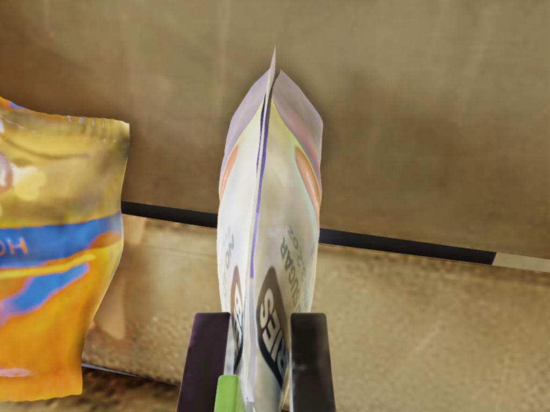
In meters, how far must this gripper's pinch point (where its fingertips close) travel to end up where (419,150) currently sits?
0.10

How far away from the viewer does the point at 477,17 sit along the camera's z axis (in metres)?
0.16

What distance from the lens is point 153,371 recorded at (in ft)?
0.81

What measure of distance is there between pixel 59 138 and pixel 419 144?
123 millimetres

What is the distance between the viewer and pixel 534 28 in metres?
0.16

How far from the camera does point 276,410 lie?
0.10 meters

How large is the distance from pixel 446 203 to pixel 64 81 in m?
0.15

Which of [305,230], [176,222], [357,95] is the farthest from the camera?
[176,222]

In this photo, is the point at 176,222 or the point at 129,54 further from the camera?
the point at 176,222

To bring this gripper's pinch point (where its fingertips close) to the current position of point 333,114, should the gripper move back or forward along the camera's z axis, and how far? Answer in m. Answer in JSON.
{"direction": "forward", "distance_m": 0.076}

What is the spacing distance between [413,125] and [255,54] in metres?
0.06

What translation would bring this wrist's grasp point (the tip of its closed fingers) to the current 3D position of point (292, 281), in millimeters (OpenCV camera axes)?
(7, -13, 0)

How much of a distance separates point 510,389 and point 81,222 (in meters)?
0.17

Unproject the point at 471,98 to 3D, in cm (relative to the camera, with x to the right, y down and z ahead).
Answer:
(6.3, -3.4, 17.5)

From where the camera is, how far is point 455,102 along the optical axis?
0.18 meters

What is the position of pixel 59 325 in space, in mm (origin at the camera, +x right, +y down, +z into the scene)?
(-80, 45, 204)

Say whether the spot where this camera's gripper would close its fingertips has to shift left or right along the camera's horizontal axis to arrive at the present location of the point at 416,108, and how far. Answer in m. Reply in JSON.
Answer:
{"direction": "right", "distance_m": 0.050}

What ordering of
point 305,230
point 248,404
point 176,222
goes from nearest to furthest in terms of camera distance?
1. point 248,404
2. point 305,230
3. point 176,222

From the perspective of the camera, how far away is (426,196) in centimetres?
19.7

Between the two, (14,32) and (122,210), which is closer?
(14,32)

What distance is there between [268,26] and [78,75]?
78mm

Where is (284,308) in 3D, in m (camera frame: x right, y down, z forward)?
(0.002, 0.021, 0.111)

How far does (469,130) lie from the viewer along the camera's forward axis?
18.0 cm

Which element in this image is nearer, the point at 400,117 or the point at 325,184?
the point at 400,117

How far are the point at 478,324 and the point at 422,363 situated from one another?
0.03m

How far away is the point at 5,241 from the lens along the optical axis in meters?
0.18

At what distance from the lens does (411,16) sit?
0.17m
